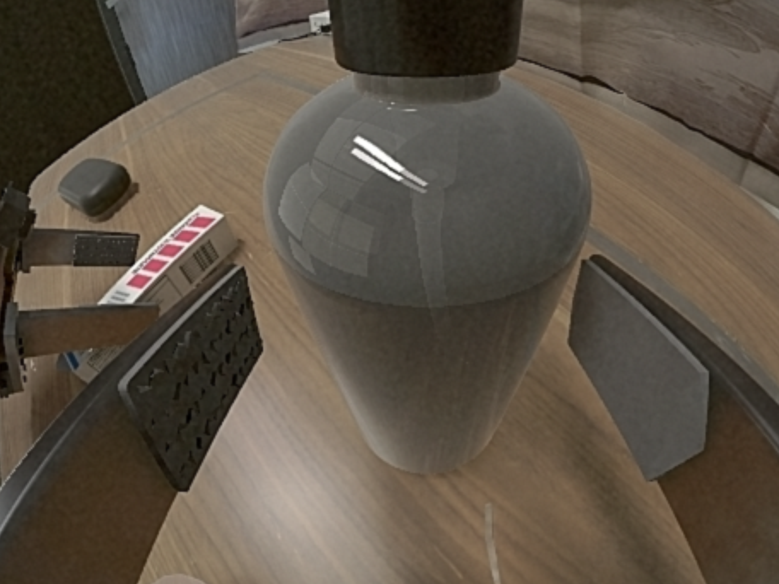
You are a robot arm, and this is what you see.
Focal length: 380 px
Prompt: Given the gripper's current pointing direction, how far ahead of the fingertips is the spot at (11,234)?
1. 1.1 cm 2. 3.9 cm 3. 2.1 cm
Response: 2

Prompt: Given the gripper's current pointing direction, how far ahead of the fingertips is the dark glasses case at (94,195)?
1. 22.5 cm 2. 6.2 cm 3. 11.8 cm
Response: 1

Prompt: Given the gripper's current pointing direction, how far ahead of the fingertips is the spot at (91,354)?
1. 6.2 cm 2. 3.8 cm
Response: 1

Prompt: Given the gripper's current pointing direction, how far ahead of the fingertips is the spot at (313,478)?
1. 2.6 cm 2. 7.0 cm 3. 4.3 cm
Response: 1

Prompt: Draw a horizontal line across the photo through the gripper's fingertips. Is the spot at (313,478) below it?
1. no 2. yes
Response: 2

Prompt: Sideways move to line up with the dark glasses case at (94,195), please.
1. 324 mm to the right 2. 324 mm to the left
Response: 2

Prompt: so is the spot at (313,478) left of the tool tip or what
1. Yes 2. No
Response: 1

